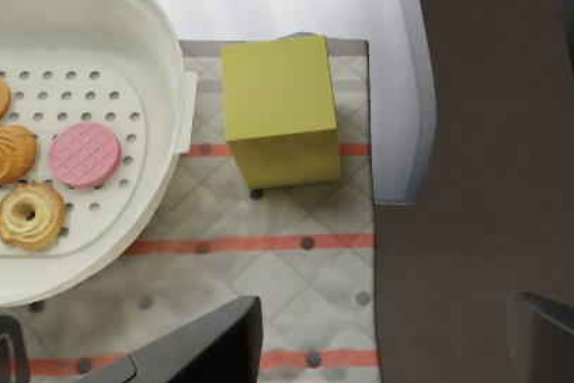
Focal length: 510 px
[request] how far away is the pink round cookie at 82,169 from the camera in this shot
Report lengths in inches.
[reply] 12.5 in
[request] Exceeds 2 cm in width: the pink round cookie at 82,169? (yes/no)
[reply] yes
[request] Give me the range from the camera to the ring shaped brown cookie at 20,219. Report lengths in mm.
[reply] 308 mm
